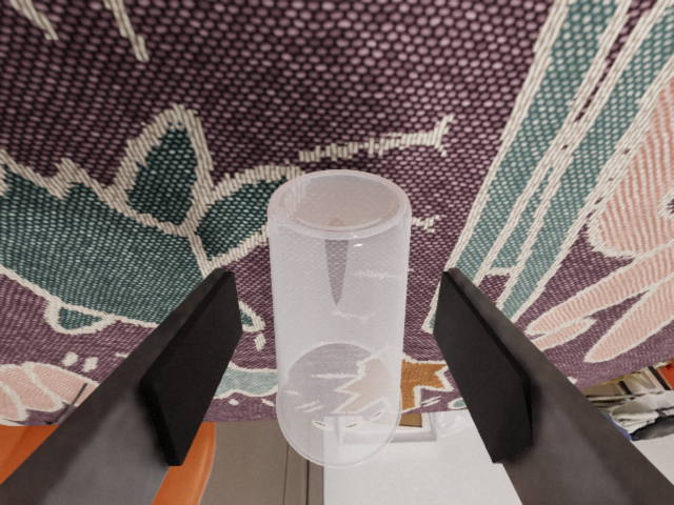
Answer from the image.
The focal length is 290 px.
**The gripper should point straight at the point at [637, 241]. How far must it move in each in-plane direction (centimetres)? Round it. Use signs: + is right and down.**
(16, -1)

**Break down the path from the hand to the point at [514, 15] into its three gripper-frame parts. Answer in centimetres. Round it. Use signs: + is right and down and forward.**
(5, -9, 1)

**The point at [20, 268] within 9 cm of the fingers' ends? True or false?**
False

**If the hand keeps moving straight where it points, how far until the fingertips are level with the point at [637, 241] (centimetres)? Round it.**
5

